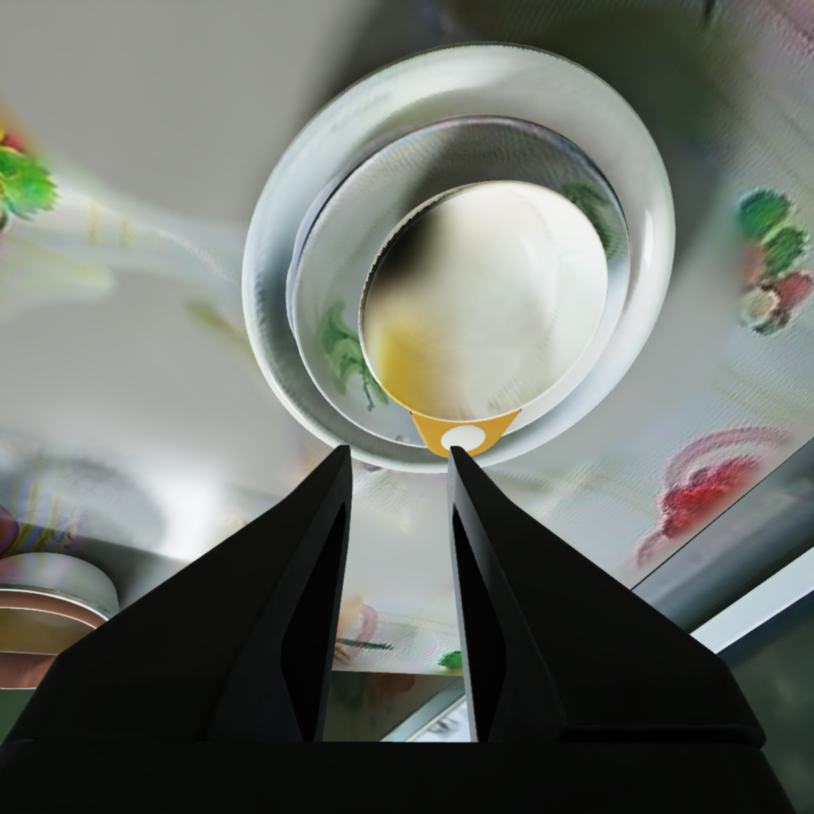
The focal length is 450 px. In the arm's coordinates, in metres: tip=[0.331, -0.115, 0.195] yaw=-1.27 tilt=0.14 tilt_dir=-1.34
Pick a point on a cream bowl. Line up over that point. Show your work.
Cream bowl: pixel (445, 339)
Where the gripper would land: (370, 312)
Error right in the image ≈ 0.041 m
Error up in the image ≈ -0.027 m
Image right, in the arm's axes = (cos(yaw), sin(yaw)) = (cos(-1.27), sin(-1.27)) = (0.296, -0.955)
Image up, in the arm's axes = (-sin(yaw), cos(yaw)) = (0.955, 0.296)
Move = error right · image right + error up · image up = 0.041 · (0.296, -0.955) + (-0.027) · (0.955, 0.296) = (-0.014, -0.047) m
Goal = tip + move = (0.331, -0.115) + (-0.014, -0.047) = (0.317, -0.162) m
Length of the move = √((-0.014)² + (-0.047)²) = 0.049 m
Lined up before the move (within 0.02 m)? 0.049 ≥ 0.02, so no
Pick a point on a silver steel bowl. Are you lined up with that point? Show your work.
Silver steel bowl: pixel (75, 583)
Where the gripper would land: (370, 312)
Error right in the image ≈ -0.198 m
Error up in the image ≈ -0.183 m
Image right, in the arm's axes = (cos(yaw), sin(yaw)) = (cos(-1.27), sin(-1.27)) = (0.296, -0.955)
Image up, in the arm's axes = (-sin(yaw), cos(yaw)) = (0.955, 0.296)
Move = error right · image right + error up · image up = -0.198 · (0.296, -0.955) + (-0.183) · (0.955, 0.296) = (-0.233, 0.135) m
Goal = tip + move = (0.331, -0.115) + (-0.233, 0.135) = (0.098, 0.020) m
Length of the move = √((-0.233)² + 0.135²) = 0.269 m
Lined up (within 0.02 m)? 0.269 ≥ 0.02, so no
